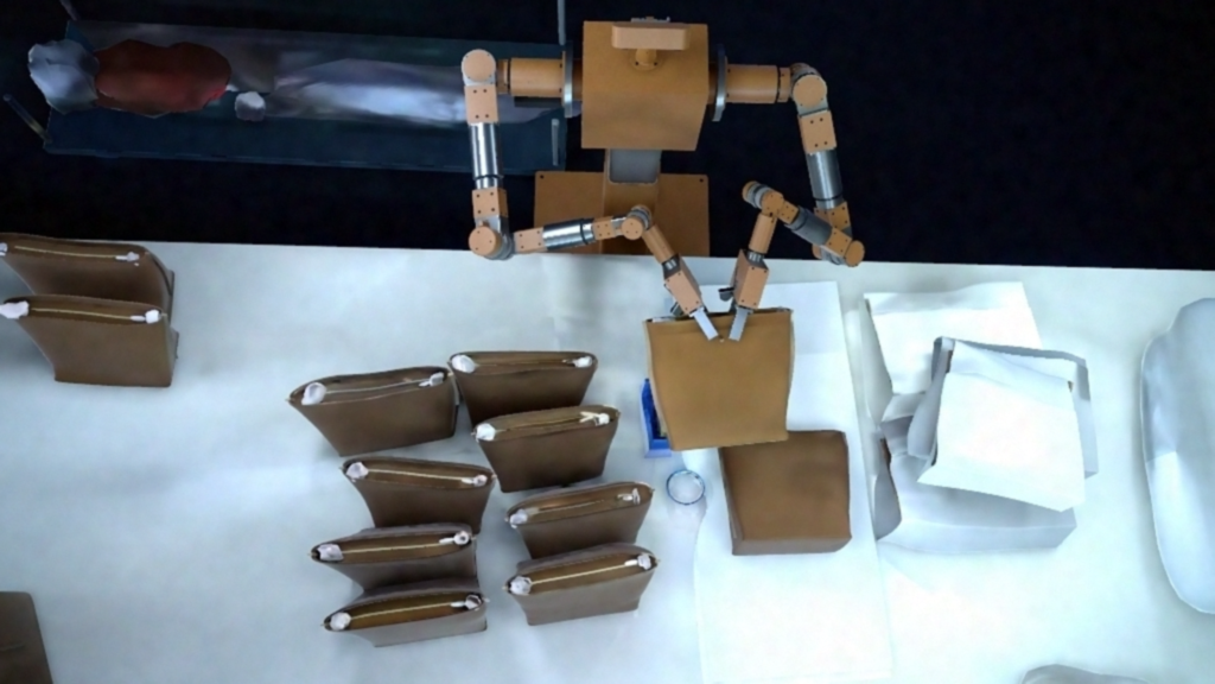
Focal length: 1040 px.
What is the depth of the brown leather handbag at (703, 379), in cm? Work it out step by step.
Real size ≈ 32.0 cm
Edges: (650, 385), (793, 370)
Apparent size = √((793 − 650)² + (385 − 370)²) = 144 px
Distance = focal length × real size ÷ apparent size = 1040 × 32.0 ÷ 144 = 231.1 cm
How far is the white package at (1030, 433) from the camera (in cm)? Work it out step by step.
Real size ≈ 31.2 cm
Edges: (939, 411), (1080, 446)
Apparent size = √((1080 − 939)² + (446 − 411)²) = 145 px
Distance = focal length × real size ÷ apparent size = 1040 × 31.2 ÷ 145 = 223.8 cm
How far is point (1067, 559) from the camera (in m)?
2.562
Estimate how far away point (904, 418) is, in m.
2.561
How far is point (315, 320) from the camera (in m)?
2.674
